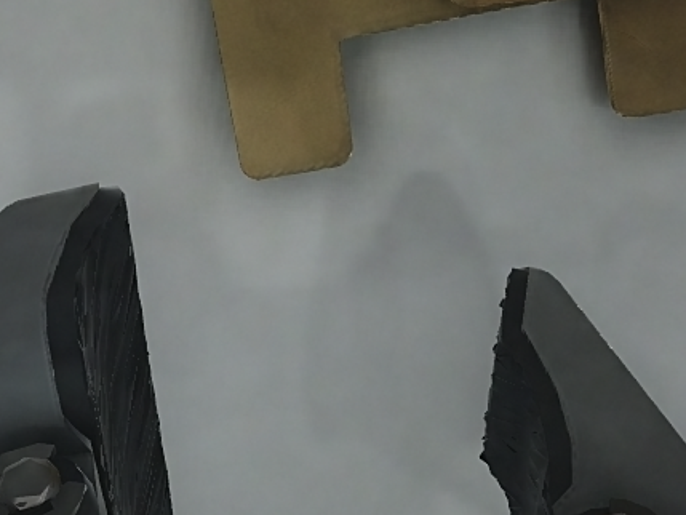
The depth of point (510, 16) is 16.9 cm.
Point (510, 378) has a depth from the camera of 11.1 cm.
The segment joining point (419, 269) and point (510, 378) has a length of 7.2 cm.
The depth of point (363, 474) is 19.5 cm.
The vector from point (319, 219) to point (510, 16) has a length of 4.7 cm.
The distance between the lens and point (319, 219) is 17.9 cm.
